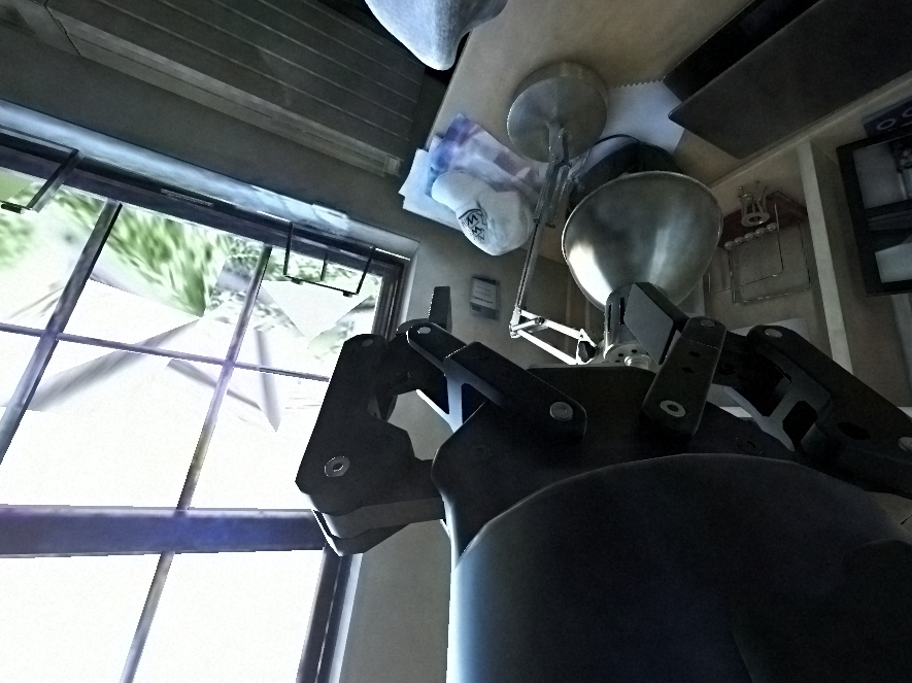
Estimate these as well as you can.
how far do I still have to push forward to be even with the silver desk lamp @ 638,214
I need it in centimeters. About 13.3 cm.
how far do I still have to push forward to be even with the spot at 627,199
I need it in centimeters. Approximately 14.9 cm.
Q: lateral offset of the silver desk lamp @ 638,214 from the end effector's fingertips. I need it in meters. 0.111 m right or so.
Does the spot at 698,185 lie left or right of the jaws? The answer is right.
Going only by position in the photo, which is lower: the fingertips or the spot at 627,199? In the photo, the fingertips appear lower than the spot at 627,199.
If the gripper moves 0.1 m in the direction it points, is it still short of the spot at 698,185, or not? yes
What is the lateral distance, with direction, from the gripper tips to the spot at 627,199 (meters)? 0.105 m right, approximately.
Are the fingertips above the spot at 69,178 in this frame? No.
